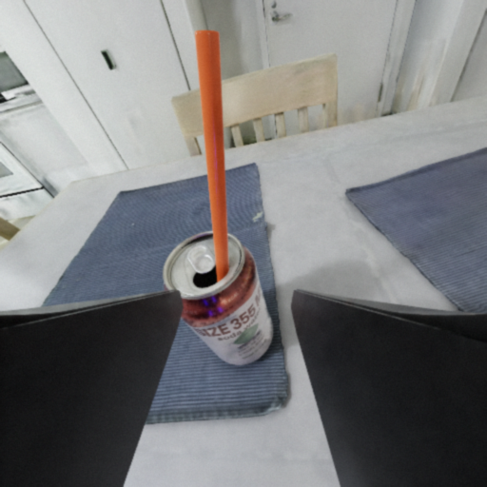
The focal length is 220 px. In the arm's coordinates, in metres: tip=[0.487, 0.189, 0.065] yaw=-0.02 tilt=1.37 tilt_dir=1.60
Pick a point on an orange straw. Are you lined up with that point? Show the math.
Orange straw: at (213, 71)
Where the gripper would land if lowered straight down: (272, 377)
Error right in the picture ≈ 0.008 m (measured in the arm's xy plane; from this camera angle, the point appears left of the landing spot)
Error up in the picture ≈ 0.047 m
Picture right, in the arm's axes = (cos(yaw), sin(yaw)) = (cos(-0.02), sin(-0.02)) = (1.000, -0.020)
Picture up, in the arm's axes = (-sin(yaw), cos(yaw)) = (0.020, 1.000)
Move = error right × picture right + error up × picture up = 0.008 × (1.000, -0.020) + 0.047 × (0.020, 1.000) = (0.009, 0.047) m
New position = tip + move = (0.487, 0.189) + (0.009, 0.047) = (0.496, 0.236) m
Length of the move = √(0.009² + 0.047²) = 0.048 m
Lined up (within 0.02 m)? 0.048 ≥ 0.02, so no
